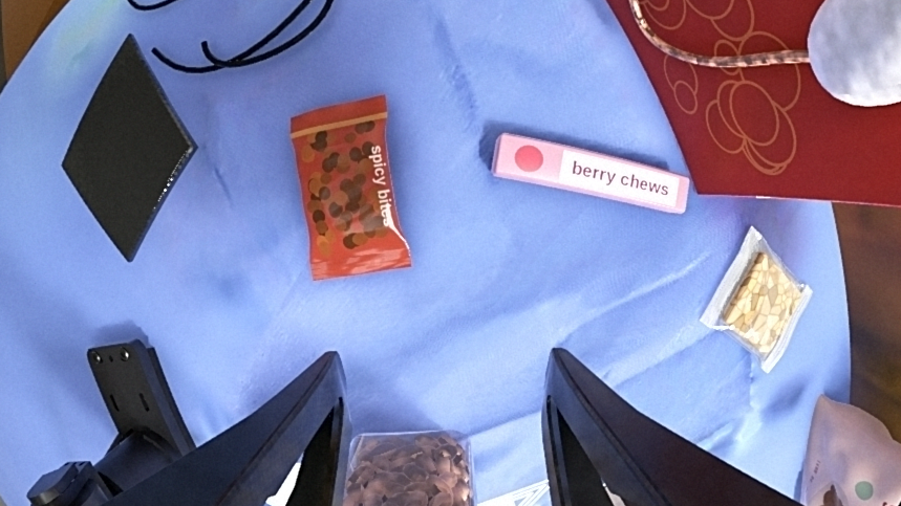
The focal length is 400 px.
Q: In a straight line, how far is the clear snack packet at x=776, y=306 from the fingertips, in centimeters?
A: It measures 24.3 cm.
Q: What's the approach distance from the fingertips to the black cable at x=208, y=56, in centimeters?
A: About 15.2 cm, forward only.
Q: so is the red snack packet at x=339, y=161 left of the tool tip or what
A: yes
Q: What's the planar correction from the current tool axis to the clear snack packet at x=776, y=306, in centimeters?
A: Shift 22.2 cm right and 5.8 cm down.
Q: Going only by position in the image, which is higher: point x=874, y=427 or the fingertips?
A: In the image, the fingertips appear higher than point x=874, y=427.
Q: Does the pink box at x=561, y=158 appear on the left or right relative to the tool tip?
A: Going by the photo, right.
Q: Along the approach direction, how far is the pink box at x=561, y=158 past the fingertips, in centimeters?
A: 11.2 cm forward.
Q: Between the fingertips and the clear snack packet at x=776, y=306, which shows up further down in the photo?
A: In the photo, the fingertips appear further down.
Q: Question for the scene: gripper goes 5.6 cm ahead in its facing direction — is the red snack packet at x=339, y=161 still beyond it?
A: yes
